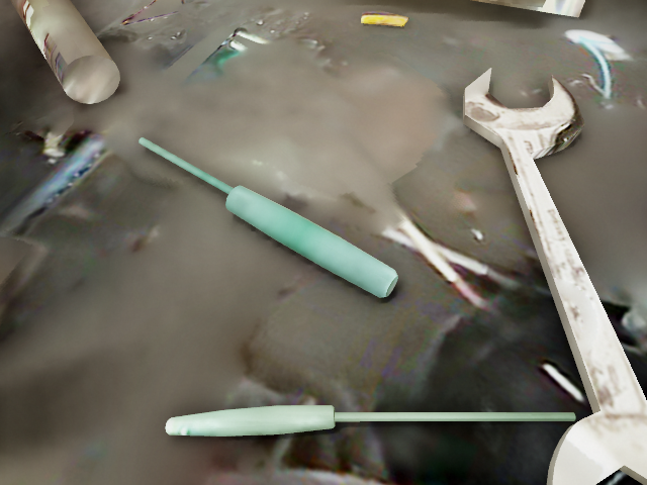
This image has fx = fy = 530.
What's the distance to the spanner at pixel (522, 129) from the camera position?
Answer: Looks like 10.9in.
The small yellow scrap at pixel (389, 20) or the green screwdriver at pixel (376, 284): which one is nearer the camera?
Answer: The green screwdriver is the nearer one.
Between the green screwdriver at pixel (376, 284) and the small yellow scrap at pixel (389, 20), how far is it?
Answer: Around 8.0in, point to point.
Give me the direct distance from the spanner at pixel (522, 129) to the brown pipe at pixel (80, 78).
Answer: roughly 9.8in
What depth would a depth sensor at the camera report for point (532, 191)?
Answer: Roughly 10.0in from the viewpoint.
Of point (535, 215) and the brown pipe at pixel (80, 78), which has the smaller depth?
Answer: Closer: point (535, 215)
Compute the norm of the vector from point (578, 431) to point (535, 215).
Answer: Roughly 3.9in.
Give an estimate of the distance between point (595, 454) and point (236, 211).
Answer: Just about 7.1in.
